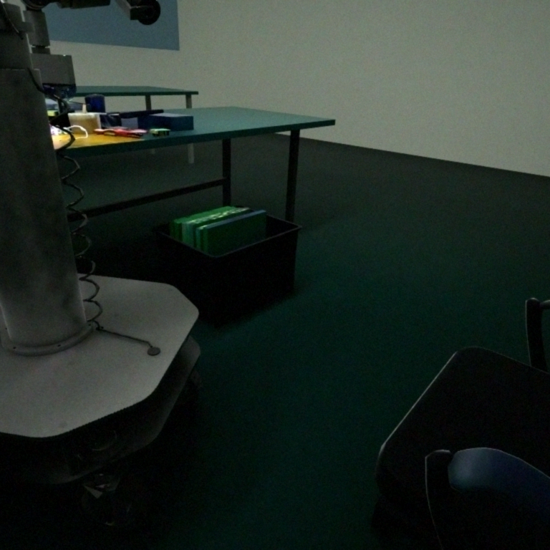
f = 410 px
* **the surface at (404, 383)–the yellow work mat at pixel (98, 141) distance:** 131 centimeters
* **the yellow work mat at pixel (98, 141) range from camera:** 136 centimeters
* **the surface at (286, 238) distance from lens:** 179 centimeters
